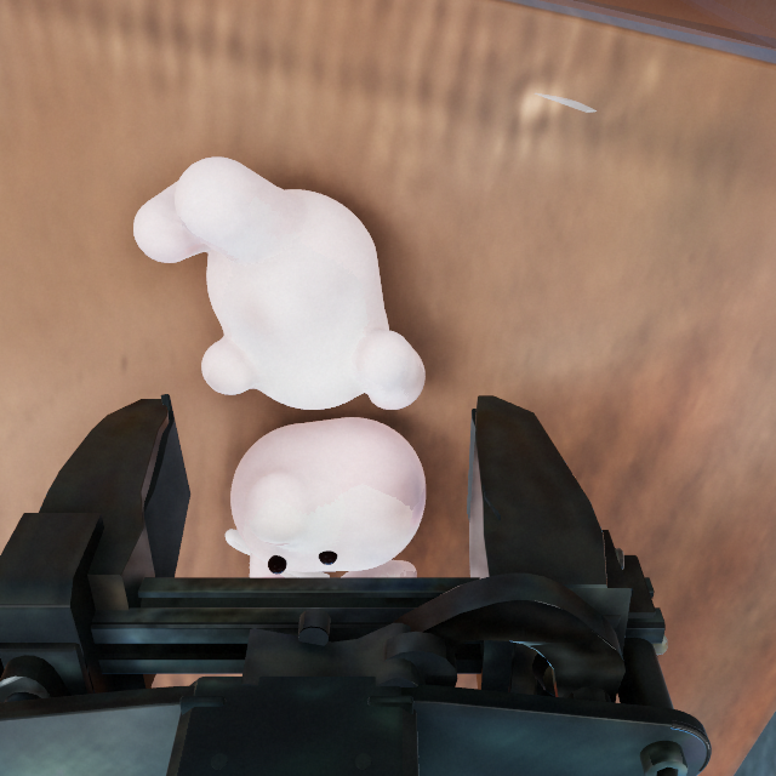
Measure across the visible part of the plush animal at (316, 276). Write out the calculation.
True size ≈ 2.9 cm
Endpoints: (220, 324), (375, 247)
Size in the image = √((375 − 220)² + (324 − 247)²) = 173 px
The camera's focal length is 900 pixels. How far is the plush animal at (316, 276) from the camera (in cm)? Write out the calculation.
Distance = focal length × true size / size in the image = 900 × 2.9 / 173 = 15.1 cm
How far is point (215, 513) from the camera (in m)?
0.20
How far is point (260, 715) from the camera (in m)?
0.11
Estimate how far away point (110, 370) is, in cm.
18.3
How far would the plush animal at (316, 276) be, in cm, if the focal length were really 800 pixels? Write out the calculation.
Distance = focal length × true size / size in the image = 800 × 2.9 / 173 = 13.4 cm
